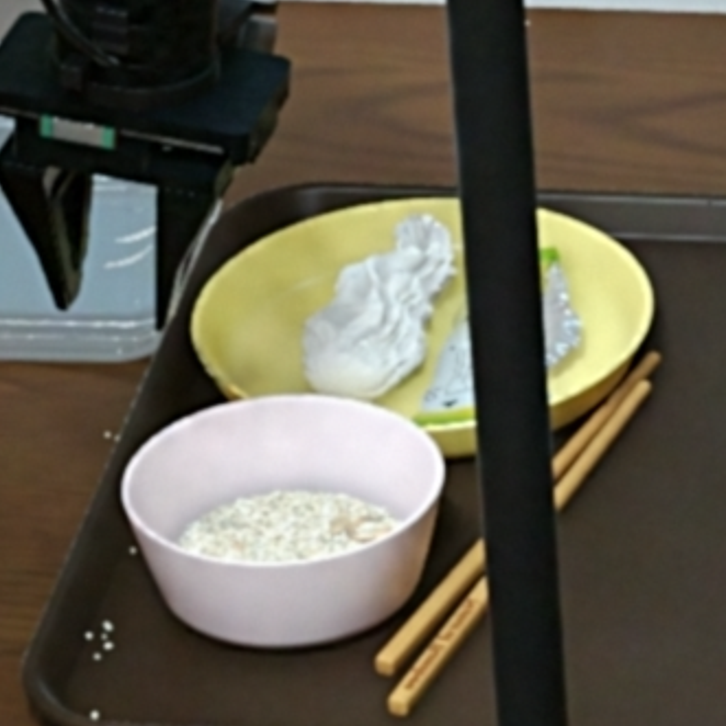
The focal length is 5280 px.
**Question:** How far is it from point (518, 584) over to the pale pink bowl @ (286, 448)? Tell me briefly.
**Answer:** It comes to 0.43 m.

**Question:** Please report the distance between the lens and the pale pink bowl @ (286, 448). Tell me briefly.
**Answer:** 2.01 m or so.

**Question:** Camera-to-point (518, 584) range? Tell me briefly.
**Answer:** 1.59 m.

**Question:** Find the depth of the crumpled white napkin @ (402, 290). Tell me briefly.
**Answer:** It's about 2.12 m away.

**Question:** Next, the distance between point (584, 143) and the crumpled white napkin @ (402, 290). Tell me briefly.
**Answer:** ~0.19 m

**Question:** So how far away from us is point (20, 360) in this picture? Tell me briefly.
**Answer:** It's roughly 2.14 m from the lens.

